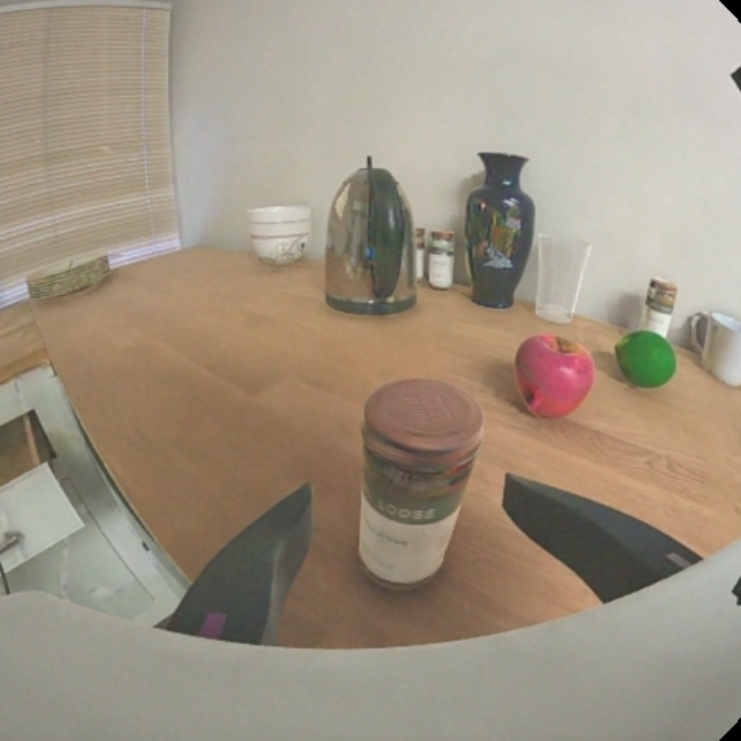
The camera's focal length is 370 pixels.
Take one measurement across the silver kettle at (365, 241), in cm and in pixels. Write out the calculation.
Real size: about 13.5 cm
Opposite edges: (326, 241), (416, 241)
Size in the image = 416 - 326 = 90 px
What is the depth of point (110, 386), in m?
0.37
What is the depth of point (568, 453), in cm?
25.8
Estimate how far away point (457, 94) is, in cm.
52.1
